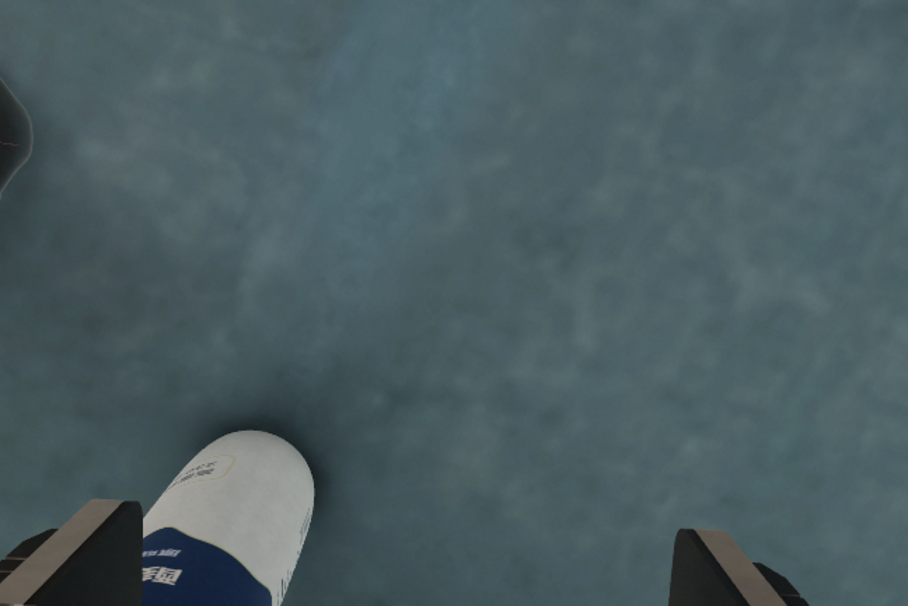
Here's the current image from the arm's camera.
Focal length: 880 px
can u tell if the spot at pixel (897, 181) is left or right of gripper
right
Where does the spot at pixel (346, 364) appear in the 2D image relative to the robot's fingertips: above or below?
above
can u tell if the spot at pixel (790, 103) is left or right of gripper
right
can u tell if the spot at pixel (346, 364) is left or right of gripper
left
